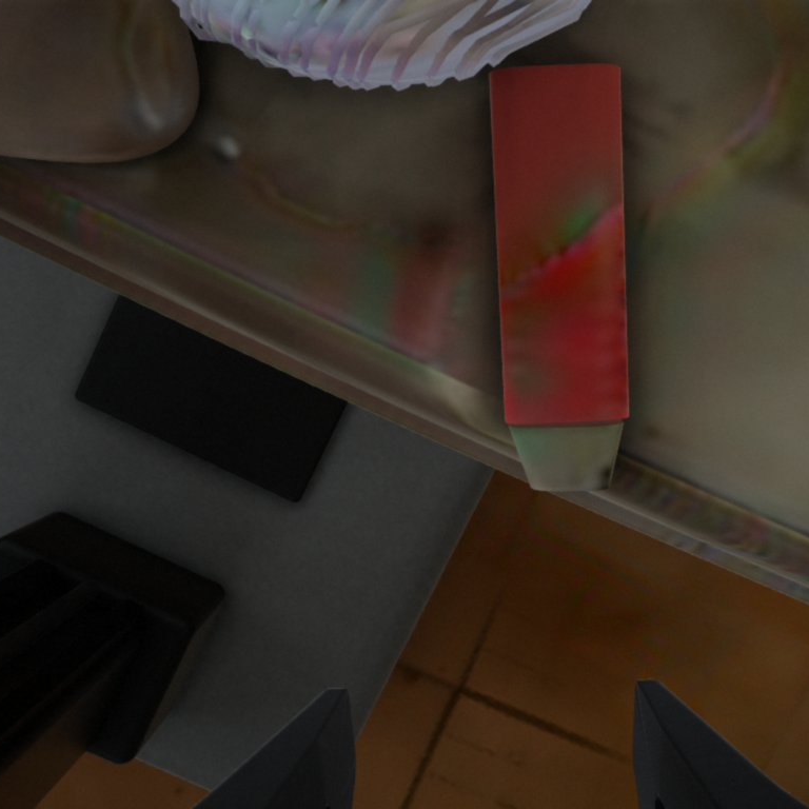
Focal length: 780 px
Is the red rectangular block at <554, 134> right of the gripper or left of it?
right
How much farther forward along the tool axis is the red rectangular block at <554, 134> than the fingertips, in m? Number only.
0.067
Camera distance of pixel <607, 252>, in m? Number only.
0.149
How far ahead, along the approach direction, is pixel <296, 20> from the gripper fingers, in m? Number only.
0.042
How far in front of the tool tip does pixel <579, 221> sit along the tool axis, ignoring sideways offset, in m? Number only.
0.064
